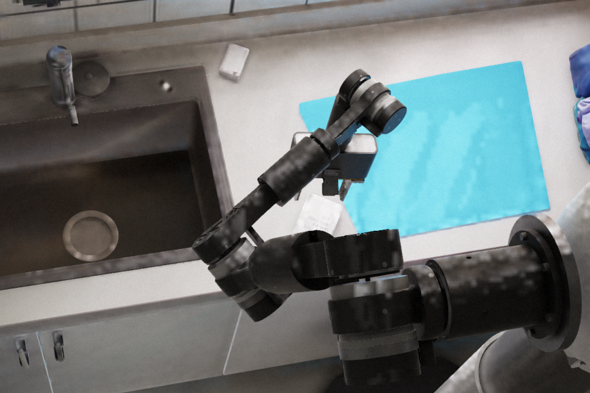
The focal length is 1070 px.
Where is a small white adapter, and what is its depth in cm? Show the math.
Location: (238, 60)
Edge pixels: (227, 77), (239, 45)
Size in the image = √((239 - 227)² + (77 - 45)²) = 34 px
True size ≈ 7.0 cm
Distance = focal length × true size / size in the image = 1070 × 7.0 / 34 = 220.3 cm
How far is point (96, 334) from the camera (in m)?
2.107
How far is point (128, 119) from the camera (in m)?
2.109
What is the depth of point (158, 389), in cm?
267.5
